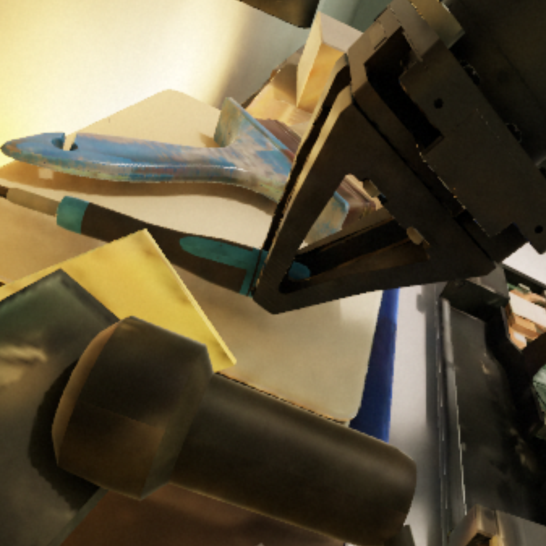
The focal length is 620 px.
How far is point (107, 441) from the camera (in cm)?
9.0
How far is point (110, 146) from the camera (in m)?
0.259
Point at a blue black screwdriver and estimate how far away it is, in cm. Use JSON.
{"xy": [222, 263], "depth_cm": 21.9}
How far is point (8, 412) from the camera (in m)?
0.092
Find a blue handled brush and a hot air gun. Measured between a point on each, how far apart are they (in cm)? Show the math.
Blue handled brush: at (255, 157), depth: about 31.0 cm
Hot air gun: at (146, 386), depth: about 9.2 cm
Offset in the image plane: about 10.9 cm
Depth offset = 31.0 - 9.2 = 21.8 cm
Straight-line distance = sqrt(offset in the image plane^2 + depth offset^2) = sqrt(10.9^2 + 21.8^2) = 24.4 cm
